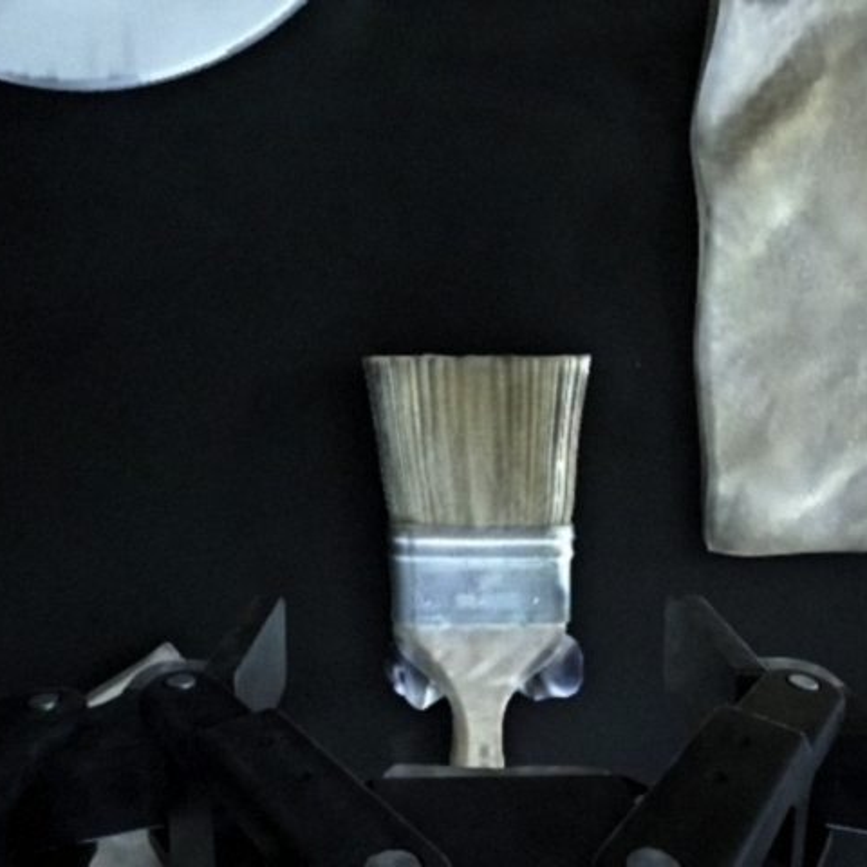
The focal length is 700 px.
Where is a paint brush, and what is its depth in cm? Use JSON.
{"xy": [510, 434], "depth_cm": 20.7}
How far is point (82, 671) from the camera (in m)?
0.234
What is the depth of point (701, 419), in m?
0.219
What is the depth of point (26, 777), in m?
0.092
